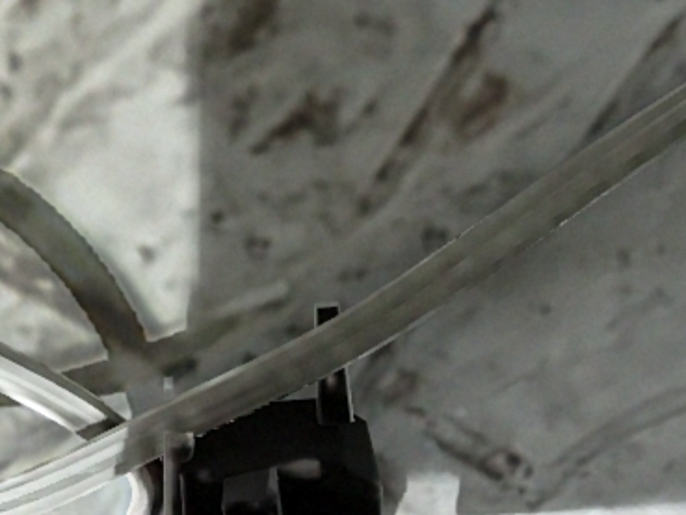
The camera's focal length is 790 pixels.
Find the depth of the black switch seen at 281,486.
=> Around 9.8 centimetres.
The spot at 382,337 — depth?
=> Around 10.0 centimetres.
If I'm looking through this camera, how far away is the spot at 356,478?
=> Around 9.9 centimetres.
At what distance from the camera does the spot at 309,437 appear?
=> Around 10.5 centimetres.
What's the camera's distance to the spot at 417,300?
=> Around 10.0 centimetres.
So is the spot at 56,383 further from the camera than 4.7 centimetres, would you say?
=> Yes.
